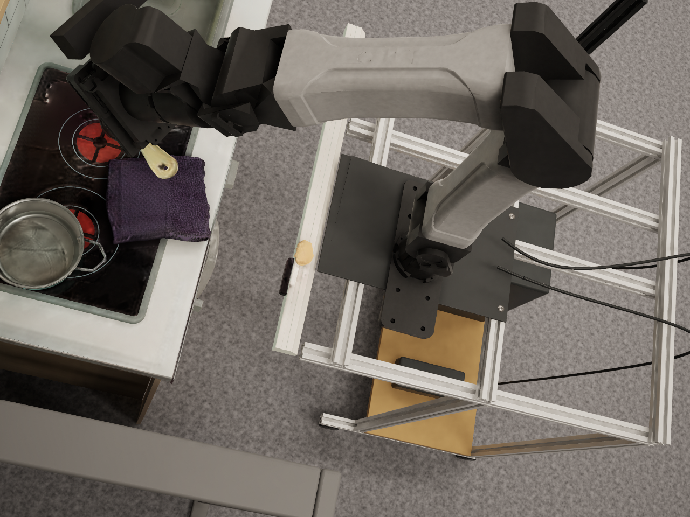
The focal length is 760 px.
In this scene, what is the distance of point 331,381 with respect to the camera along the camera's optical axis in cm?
155.2

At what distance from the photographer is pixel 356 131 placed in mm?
1013

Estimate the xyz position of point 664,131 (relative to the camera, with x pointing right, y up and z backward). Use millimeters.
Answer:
(846, 336, -2002)

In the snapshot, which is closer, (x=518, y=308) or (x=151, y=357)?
(x=151, y=357)

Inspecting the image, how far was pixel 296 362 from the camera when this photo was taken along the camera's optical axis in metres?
1.542

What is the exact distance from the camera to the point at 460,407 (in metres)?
1.025

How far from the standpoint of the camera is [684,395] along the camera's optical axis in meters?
1.791

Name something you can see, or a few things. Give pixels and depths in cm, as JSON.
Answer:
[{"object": "metal pan", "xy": [40, 263], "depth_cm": 82.7}, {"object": "purple cloth", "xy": [154, 218], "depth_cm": 86.3}]

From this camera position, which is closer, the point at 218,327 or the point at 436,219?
the point at 436,219

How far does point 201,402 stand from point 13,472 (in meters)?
0.347

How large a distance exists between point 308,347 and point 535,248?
356 mm

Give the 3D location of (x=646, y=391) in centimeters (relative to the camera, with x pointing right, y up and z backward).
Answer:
(70.1, -30.9, -176.3)

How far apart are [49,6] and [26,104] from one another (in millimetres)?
137

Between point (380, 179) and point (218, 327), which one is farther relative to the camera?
point (218, 327)

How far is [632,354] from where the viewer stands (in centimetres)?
178.1

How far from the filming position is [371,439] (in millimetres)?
1542

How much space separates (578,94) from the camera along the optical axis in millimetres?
586

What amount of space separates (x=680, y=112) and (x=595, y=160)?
33.2cm
